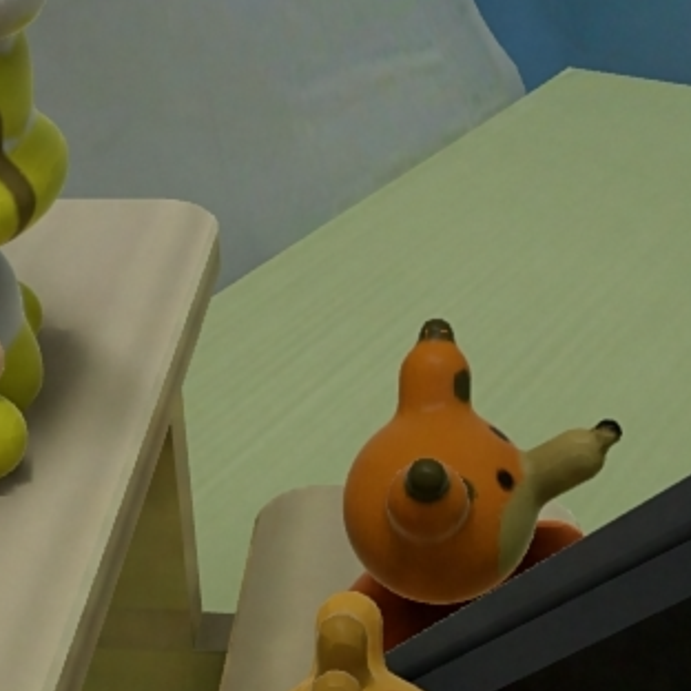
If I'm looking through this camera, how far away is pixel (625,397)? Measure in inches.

13.5

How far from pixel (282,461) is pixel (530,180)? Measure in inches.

7.2

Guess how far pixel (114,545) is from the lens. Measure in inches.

5.4

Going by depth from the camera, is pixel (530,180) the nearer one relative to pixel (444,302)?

No

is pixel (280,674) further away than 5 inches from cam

Yes

